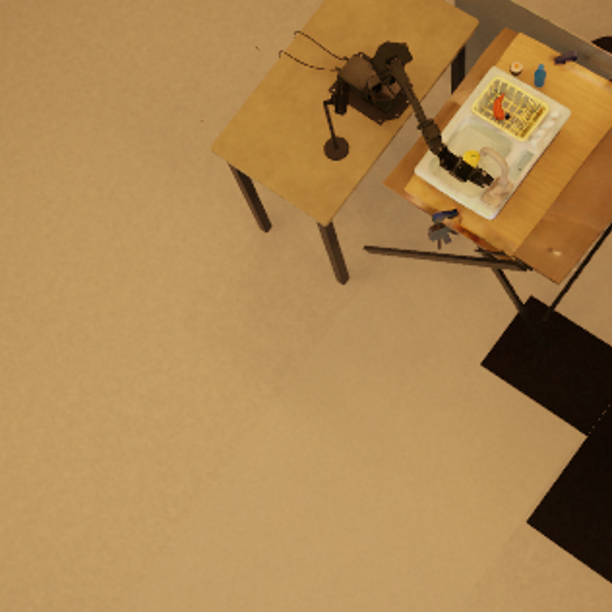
From the lens, the spot at pixel (237, 128) is about 3.49 m away.
Between the spot at pixel (459, 171) and the yellow dish rack near (537, 115), the distance is 0.34 m.
The distance from the spot at pixel (237, 128) to the spot at pixel (456, 93) is 0.66 m.
The camera is separated from the spot at pixel (459, 171) by 3.13 m.
The spot at pixel (520, 248) and the spot at pixel (479, 134) sit about 0.38 m from each other.
From the lens, the spot at pixel (444, 186) is about 3.23 m away.
Along the camera's viewing axis, the yellow dish rack near (537, 115) is 3.29 m out.
